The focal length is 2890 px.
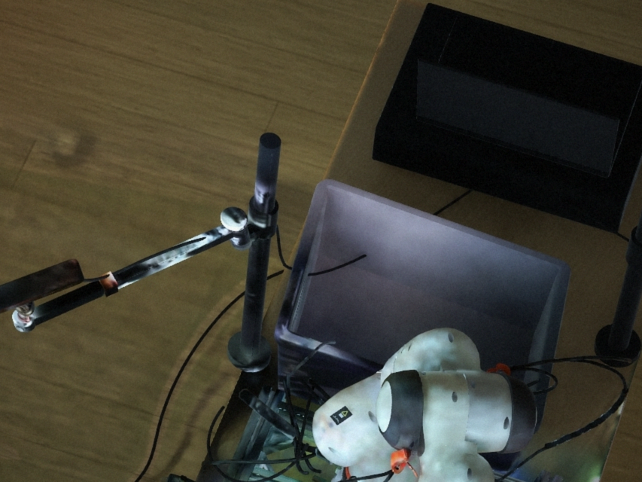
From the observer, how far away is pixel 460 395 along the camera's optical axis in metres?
3.859

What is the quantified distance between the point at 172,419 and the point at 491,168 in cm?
98.7

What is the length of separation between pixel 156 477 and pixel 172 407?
0.524 feet

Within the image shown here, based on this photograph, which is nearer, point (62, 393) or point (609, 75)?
point (609, 75)

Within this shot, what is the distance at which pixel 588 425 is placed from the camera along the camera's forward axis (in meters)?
4.235

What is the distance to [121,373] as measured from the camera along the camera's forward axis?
5575 millimetres

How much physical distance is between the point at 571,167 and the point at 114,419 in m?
1.143

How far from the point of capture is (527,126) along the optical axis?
15.655 ft

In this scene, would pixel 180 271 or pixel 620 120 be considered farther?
pixel 180 271

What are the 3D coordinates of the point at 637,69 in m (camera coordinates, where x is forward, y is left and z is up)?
(4.964, -0.543, 0.294)

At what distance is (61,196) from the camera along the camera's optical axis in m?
5.816

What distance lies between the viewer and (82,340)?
5615 millimetres

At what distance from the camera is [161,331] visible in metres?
5.637

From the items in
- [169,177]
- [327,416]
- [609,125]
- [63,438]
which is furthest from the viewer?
[169,177]

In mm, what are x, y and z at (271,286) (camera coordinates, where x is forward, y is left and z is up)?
(5716, 98, -90)

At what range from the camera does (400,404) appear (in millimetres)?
3844

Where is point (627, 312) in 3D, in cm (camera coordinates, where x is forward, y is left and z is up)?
(464.5, -49.3, -11.6)

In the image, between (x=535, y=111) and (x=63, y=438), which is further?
(x=63, y=438)

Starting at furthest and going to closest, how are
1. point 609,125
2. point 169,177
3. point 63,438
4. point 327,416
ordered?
point 169,177 → point 63,438 → point 609,125 → point 327,416

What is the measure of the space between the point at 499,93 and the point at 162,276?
48.34 inches

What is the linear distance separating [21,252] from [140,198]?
27.2cm

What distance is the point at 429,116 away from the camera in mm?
4865

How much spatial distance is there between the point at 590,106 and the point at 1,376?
1.342m
